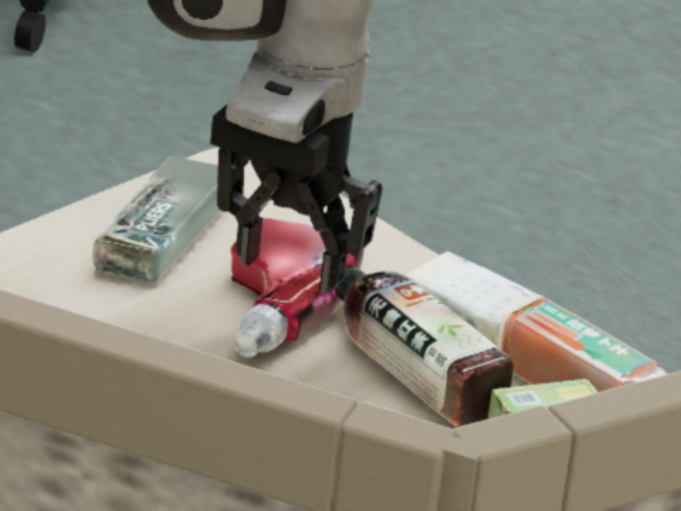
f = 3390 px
Query: how far apart the dark brown bottle at <450, 366> and the rectangular box at <190, 205>
Answer in m.
Result: 0.33 meters
Query: Report the point-to-point distance between the spot at <352, 320> and the spot at <552, 415>. Answer in m.
Result: 1.78 meters
Query: Say the depth of the spot at <433, 388>. Answer in m.
Result: 2.72 meters
Query: Please estimate how far the spot at <331, 44> lies from the spot at <368, 389>. Answer in m.
Result: 0.30 meters
Query: What's the depth of the dark brown bottle at <450, 366> in this frame, in m?
Result: 2.69 meters
Query: Along the camera's viewing axis, how much farther is the spot at <292, 315> than the spot at <169, 507>, in m?
Result: 1.73 meters
Query: What distance separates the spot at <433, 388> from the spot at <169, 507>, in m?
Result: 1.67 meters
Query: Please identify which of the rectangular box at <190, 205> and the spot at <552, 415> is nearest the camera.
Result: The spot at <552, 415>
